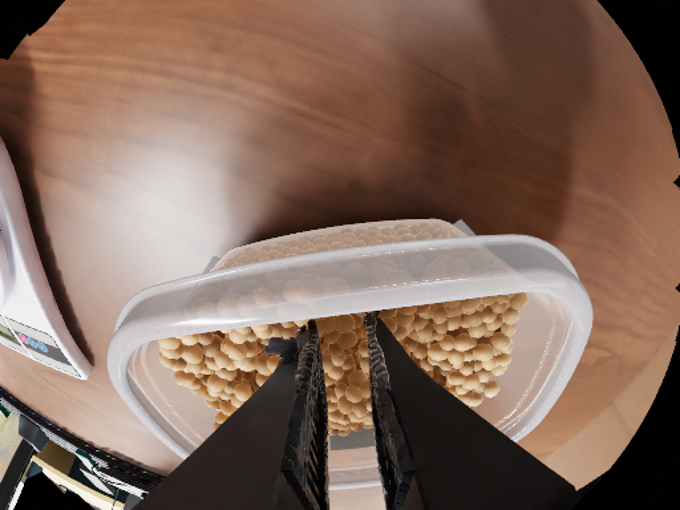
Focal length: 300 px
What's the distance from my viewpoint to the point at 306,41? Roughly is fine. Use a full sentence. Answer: Relative to the camera, the point at 306,41 sits at a depth of 4 in.
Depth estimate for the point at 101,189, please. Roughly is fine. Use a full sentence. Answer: Measured from the camera, the point at 101,189 is 5 in away.
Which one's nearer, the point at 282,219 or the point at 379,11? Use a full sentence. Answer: Of the point at 282,219 and the point at 379,11, the camera is closer to the point at 379,11.
